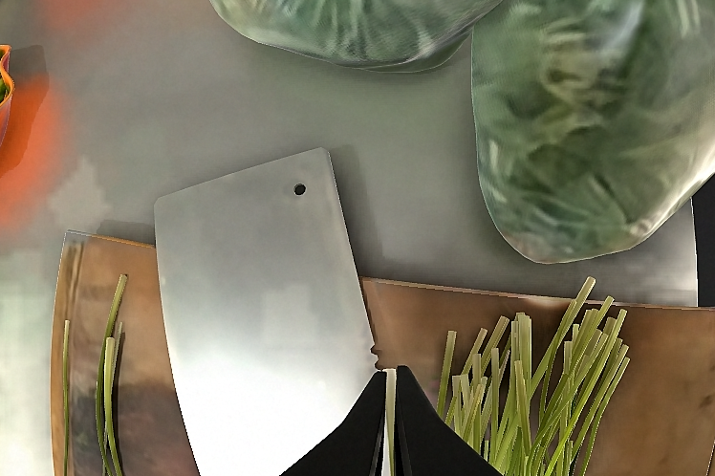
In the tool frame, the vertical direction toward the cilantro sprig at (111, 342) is down.
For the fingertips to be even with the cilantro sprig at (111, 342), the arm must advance 4cm.
